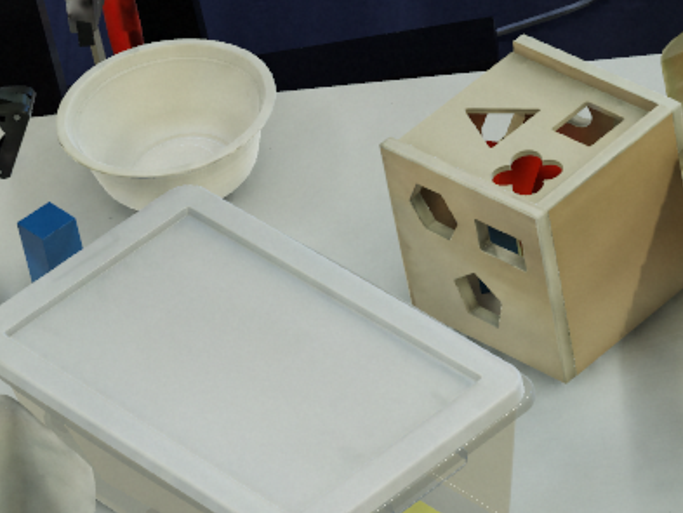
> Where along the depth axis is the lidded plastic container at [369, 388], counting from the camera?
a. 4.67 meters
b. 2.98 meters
b. 2.98 meters
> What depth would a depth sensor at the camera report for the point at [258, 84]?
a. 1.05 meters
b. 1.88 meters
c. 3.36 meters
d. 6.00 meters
c. 3.36 meters
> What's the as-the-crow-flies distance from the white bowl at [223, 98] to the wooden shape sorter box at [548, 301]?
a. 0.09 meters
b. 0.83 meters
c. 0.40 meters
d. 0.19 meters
c. 0.40 meters
